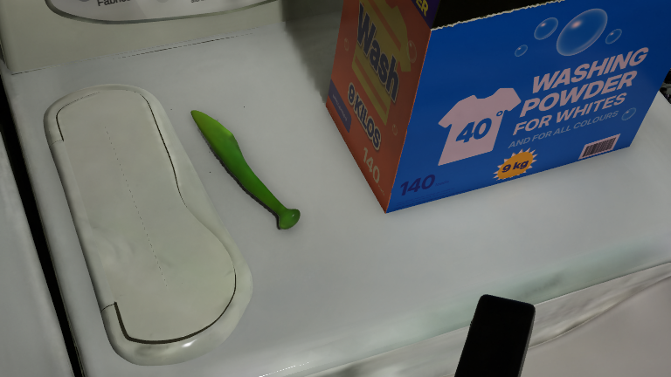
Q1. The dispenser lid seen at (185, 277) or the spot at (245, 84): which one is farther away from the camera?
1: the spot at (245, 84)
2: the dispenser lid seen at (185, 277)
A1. 1: the spot at (245, 84)

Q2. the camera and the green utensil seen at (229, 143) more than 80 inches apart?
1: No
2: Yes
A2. 1: No

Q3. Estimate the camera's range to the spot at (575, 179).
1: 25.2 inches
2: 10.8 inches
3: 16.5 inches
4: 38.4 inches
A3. 4: 38.4 inches

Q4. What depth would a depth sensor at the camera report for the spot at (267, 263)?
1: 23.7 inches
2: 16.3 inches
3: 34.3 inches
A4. 3: 34.3 inches

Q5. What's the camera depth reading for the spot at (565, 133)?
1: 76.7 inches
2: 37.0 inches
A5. 2: 37.0 inches

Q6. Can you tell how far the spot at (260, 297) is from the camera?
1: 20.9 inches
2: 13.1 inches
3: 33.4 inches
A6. 3: 33.4 inches

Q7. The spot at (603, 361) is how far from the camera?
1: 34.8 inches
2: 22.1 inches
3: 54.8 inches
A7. 1: 34.8 inches

